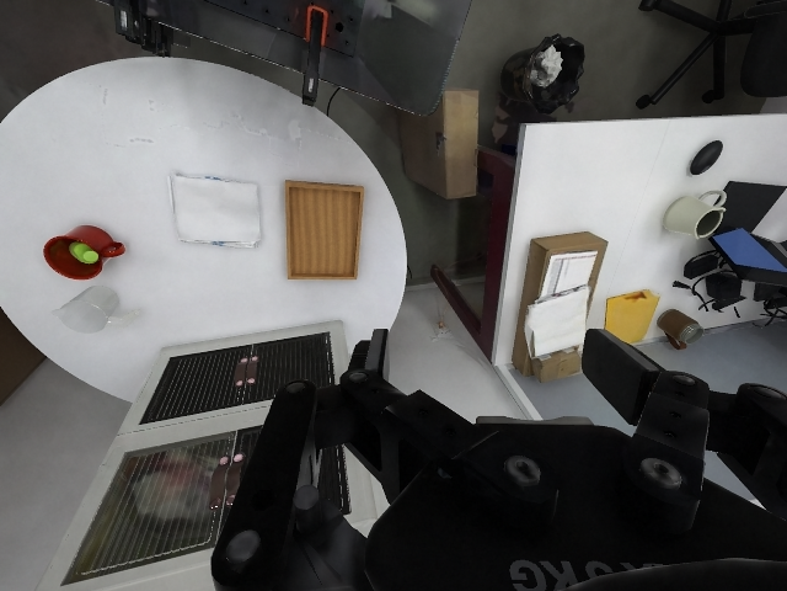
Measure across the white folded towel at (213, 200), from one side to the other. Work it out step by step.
Real size ~ 14.7 cm
Edges: (209, 243), (216, 177)
Size in the image = sqrt((216 - 209)**2 + (243 - 177)**2) = 66 px
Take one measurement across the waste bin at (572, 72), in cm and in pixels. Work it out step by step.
Real size ~ 28.6 cm
Edges: (512, 54), (579, 86)
Size in the image = sqrt((579 - 512)**2 + (86 - 54)**2) = 74 px
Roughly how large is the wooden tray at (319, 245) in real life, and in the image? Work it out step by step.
Real size ~ 20.5 cm
Edges: (322, 273), (324, 189)
Size in the image = sqrt((324 - 322)**2 + (273 - 189)**2) = 84 px
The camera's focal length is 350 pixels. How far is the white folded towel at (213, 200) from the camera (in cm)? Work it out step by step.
Distance = focal length * real size / size in the image = 350 * 14.7 / 66 = 78.0 cm
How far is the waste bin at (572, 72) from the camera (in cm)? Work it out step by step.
Distance = focal length * real size / size in the image = 350 * 28.6 / 74 = 135.3 cm
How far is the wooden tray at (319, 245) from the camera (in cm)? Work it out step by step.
Distance = focal length * real size / size in the image = 350 * 20.5 / 84 = 85.4 cm
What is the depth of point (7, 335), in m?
1.208
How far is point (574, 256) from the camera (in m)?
0.916
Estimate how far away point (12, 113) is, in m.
0.607
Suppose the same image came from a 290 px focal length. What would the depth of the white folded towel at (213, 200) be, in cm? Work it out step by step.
Distance = focal length * real size / size in the image = 290 * 14.7 / 66 = 64.6 cm
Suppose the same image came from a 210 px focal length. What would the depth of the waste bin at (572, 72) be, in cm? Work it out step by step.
Distance = focal length * real size / size in the image = 210 * 28.6 / 74 = 81.2 cm
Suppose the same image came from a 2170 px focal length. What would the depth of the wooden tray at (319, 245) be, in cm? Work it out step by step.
Distance = focal length * real size / size in the image = 2170 * 20.5 / 84 = 529.6 cm
